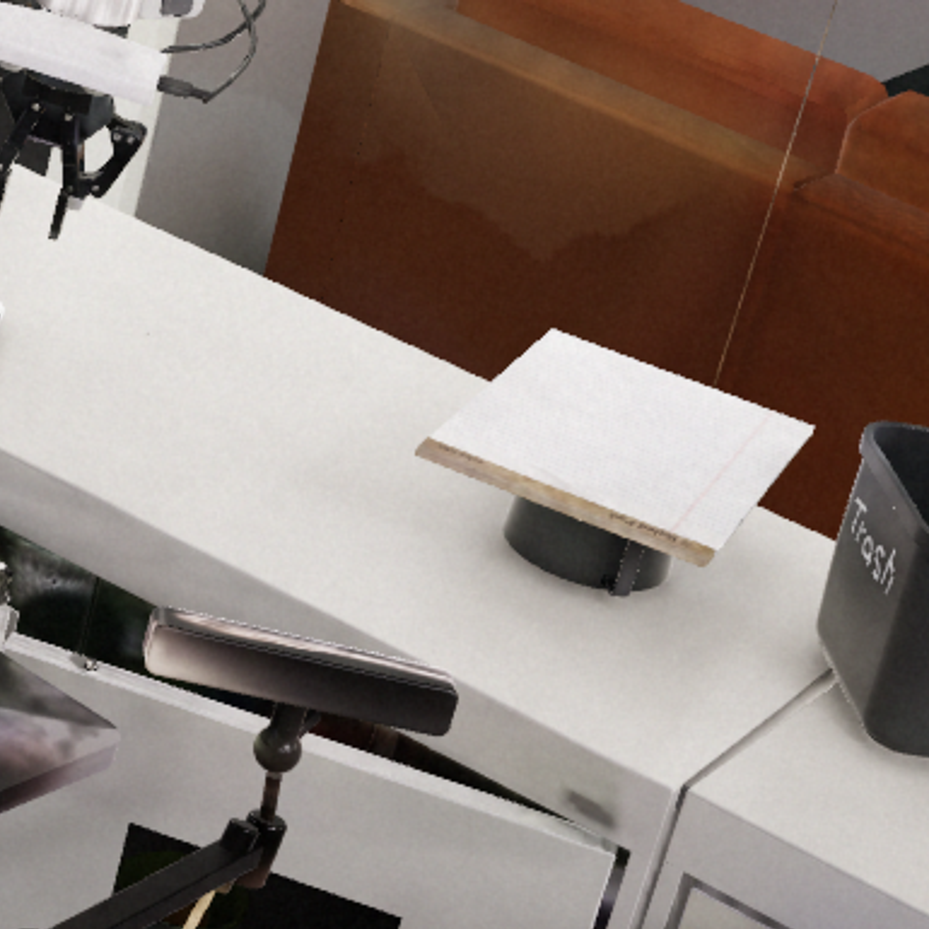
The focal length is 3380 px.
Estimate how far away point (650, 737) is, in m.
2.23
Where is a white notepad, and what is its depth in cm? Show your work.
Position in the image: (546, 447)
Endpoints: (480, 392), (759, 497)
Apparent size = √((759 − 480)² + (497 − 392)²) = 298 px
Real size ≈ 21.5 cm
Distance = focal length × real size / apparent size = 3380 × 21.5 / 298 = 243.9 cm
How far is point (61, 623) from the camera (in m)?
2.60
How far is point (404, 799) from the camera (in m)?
2.24
